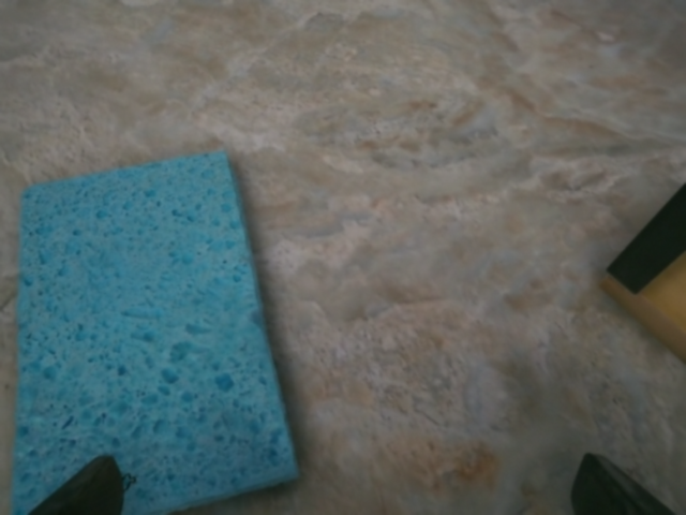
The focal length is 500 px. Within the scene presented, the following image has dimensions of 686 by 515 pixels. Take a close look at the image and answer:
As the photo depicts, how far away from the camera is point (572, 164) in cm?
21.0

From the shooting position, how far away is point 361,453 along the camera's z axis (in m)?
0.153

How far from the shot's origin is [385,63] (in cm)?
23.8

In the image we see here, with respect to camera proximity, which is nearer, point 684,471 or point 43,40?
point 684,471

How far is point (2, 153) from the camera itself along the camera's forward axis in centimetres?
20.9

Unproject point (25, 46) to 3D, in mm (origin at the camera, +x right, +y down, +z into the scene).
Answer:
(-152, -101, 241)

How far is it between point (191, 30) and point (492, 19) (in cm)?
15.1

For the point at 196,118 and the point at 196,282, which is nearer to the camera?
the point at 196,282

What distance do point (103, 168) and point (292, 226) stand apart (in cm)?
8.3

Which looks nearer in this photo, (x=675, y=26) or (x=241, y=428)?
(x=241, y=428)

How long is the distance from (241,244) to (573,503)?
120mm

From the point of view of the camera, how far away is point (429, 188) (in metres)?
0.203

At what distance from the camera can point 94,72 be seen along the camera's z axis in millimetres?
233

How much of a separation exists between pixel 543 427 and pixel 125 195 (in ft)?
0.532

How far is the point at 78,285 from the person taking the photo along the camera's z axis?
0.538ft

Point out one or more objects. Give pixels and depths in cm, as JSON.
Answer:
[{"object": "blue cleaning sponge", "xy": [177, 318], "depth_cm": 15.9}]

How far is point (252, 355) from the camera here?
154 mm

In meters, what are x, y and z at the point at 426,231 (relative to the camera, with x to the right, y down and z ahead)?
(0.032, -0.010, 0.193)
